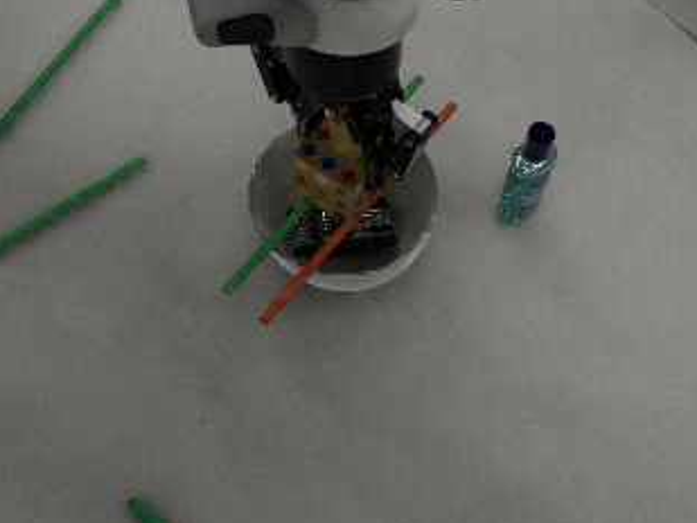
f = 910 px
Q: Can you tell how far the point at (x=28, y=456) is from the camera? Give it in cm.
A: 71.5 centimeters.
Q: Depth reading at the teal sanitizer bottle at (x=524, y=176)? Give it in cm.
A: 73.6 centimeters.
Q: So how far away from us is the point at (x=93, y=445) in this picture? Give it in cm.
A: 71.8 centimeters.
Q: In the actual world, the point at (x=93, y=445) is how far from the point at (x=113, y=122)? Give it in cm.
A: 29.8 centimeters.
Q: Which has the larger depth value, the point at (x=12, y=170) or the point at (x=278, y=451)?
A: The point at (x=12, y=170).
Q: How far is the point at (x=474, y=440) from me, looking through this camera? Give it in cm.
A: 71.9 centimeters.
